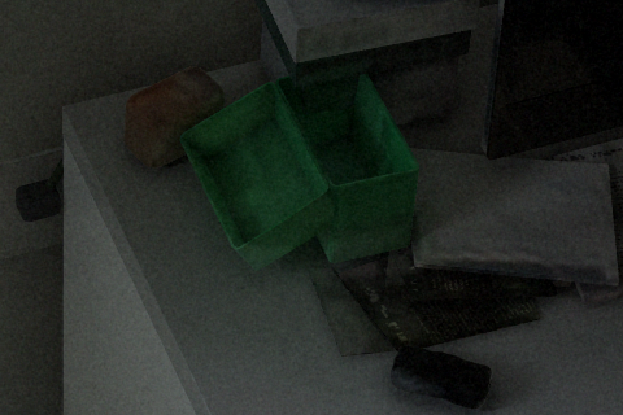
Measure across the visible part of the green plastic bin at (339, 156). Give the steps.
True size ≈ 15.4 cm
Opposite edges: (219, 222), (401, 133)
Apparent size = √((401 - 219)² + (222 - 133)²) = 203 px
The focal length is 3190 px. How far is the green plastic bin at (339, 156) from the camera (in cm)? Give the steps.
Distance = focal length × true size / apparent size = 3190 × 15.4 / 203 = 242.0 cm
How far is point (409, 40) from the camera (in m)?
2.46
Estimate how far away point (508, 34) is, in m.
2.38
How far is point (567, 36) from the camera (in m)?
2.42
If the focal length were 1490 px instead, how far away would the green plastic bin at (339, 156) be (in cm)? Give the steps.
Distance = focal length × true size / apparent size = 1490 × 15.4 / 203 = 113.0 cm
